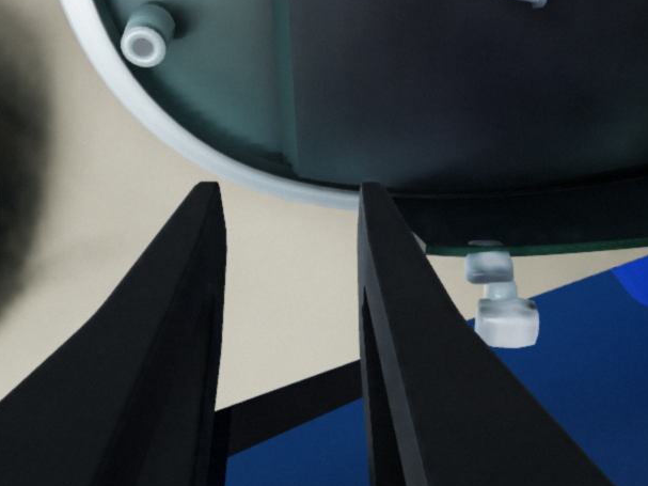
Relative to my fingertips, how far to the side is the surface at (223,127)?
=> 1.9 centimetres left.
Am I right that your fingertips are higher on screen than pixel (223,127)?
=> No.
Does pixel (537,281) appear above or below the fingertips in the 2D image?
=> Below.
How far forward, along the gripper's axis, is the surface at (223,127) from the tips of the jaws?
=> 5.5 centimetres.
